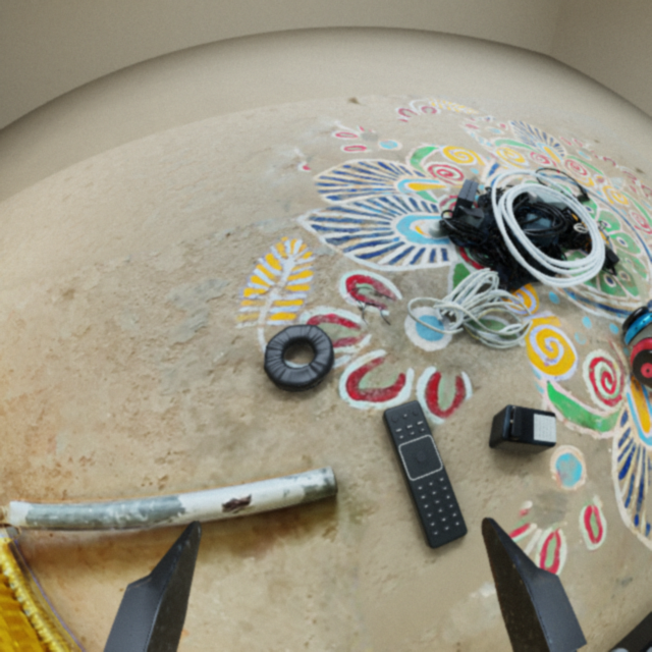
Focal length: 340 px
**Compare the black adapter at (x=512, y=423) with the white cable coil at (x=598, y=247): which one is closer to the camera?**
The black adapter is closer to the camera.

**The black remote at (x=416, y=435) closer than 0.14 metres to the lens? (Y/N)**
N.

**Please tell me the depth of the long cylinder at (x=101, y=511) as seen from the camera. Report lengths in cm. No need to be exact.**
It's 26 centimetres away.

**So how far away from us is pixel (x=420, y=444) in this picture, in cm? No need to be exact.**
The camera is 33 centimetres from pixel (x=420, y=444).

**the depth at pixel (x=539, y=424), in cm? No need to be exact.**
Pixel (x=539, y=424) sits about 31 centimetres away.

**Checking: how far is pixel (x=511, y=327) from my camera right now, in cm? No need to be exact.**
Pixel (x=511, y=327) sits about 41 centimetres away.

